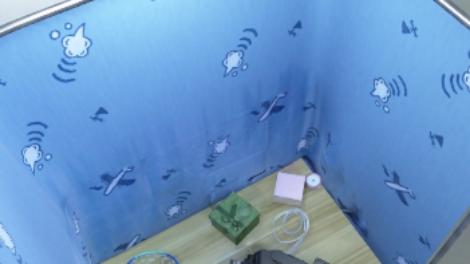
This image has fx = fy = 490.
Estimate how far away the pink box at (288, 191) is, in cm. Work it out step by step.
Real size ≈ 13.7 cm
Opposite edges: (286, 204), (291, 174)
Apparent size = √((291 − 286)² + (204 − 174)²) = 30 px
Distance = focal length × real size / apparent size = 490 × 13.7 / 30 = 223.8 cm
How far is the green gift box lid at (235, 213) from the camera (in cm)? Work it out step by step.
Real size ≈ 16.0 cm
Opposite edges: (221, 228), (247, 202)
Apparent size = √((247 − 221)² + (228 − 202)²) = 37 px
Distance = focal length × real size / apparent size = 490 × 16.0 / 37 = 211.9 cm
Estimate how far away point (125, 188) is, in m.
1.736
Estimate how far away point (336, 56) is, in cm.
162.5
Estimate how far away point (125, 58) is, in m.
1.301
